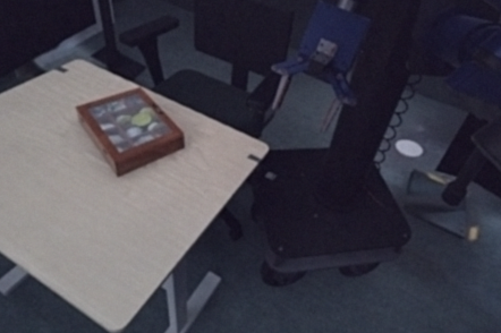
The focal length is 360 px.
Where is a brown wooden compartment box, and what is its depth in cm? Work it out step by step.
Position in the image: (118, 134)
Edge pixels: (94, 143), (164, 112)
Apparent size = √((164 − 94)² + (143 − 112)²) = 77 px
True size ≈ 20.3 cm
Depth = focal length × true size ÷ apparent size = 360 × 20.3 ÷ 77 = 94.9 cm
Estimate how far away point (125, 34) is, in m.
1.31
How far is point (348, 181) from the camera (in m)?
1.23
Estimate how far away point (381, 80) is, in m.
0.98
